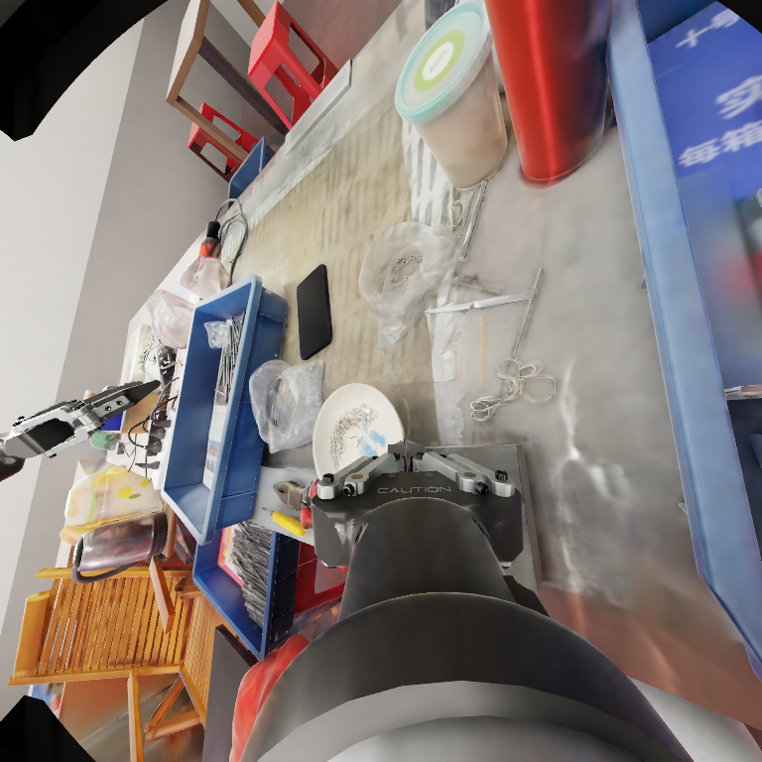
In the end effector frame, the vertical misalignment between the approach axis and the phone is 15.7 cm up.
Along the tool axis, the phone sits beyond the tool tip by 20.4 cm.
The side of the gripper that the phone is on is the left.
